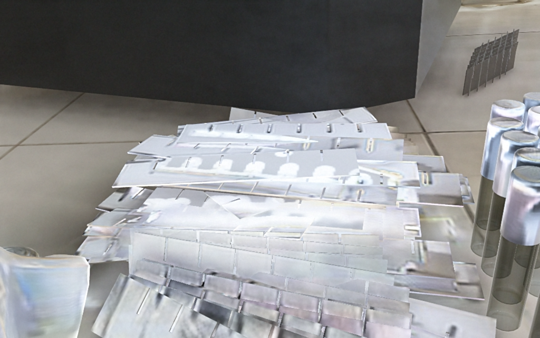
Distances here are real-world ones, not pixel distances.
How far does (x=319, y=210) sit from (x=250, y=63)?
174 millimetres

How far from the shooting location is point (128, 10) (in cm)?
43.6

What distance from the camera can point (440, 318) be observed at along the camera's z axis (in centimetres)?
22.8

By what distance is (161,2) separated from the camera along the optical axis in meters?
0.419

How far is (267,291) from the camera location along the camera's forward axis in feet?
0.755

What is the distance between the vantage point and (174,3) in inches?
16.30

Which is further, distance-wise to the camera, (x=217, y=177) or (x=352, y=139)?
(x=352, y=139)

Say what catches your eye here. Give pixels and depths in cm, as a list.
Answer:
- slotted strip [309,168]: 27.1 cm
- grey cardboard divider grid [483,58]: 56.6 cm

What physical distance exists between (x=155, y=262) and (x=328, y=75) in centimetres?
21.1

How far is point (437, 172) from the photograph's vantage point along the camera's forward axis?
0.295 meters

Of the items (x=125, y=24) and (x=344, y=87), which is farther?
(x=125, y=24)

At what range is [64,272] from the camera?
0.606 feet

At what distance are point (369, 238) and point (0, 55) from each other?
47.5cm

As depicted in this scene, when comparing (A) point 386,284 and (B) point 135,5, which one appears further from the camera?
(B) point 135,5

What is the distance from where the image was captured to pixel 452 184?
0.937 ft

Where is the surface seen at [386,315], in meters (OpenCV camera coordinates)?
(0.051, 0.064, 0.213)

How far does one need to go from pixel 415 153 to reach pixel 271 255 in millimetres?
151

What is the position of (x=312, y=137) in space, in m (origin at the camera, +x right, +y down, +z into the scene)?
(0.027, -0.020, 0.311)
